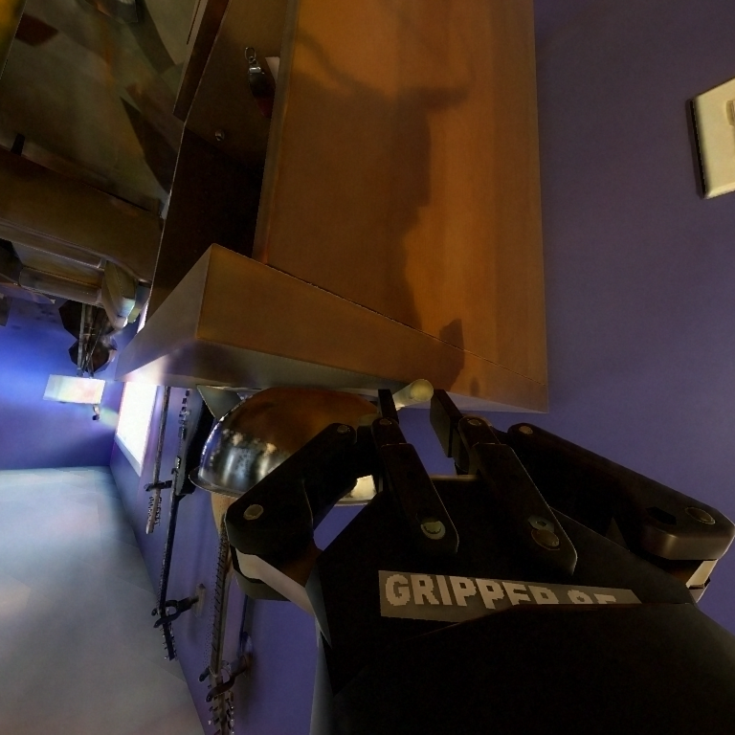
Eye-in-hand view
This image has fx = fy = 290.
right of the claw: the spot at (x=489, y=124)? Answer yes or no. Yes.
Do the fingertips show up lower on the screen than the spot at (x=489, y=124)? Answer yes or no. Yes.
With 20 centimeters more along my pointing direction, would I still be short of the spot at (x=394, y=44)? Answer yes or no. No.
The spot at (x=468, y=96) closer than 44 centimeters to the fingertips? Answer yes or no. Yes.
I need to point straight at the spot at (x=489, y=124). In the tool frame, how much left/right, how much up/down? Right: 9.6 centimeters; up: 21.1 centimeters.
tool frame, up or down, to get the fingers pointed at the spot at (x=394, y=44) Up.
